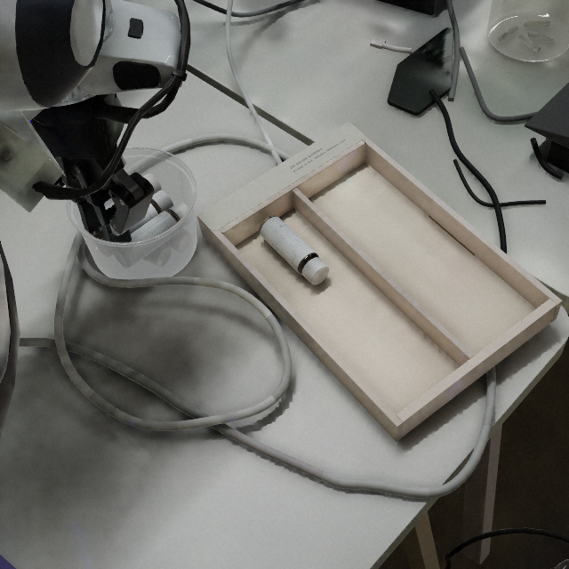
From the camera, how far is the light wooden divided tray at pixel x=371, y=330? No need to be exact. Reply in plain English.
78 centimetres from the camera.

how far away is the small bottle at pixel x=284, y=240 from the camera in this shot
No need to be exact. Reply in plain English.
It's 81 centimetres away.

Say the depth of the light grey cable at pixel x=486, y=431. No need to be exact. Reply in plain English.
The camera is 71 centimetres from the light grey cable at pixel x=486, y=431.

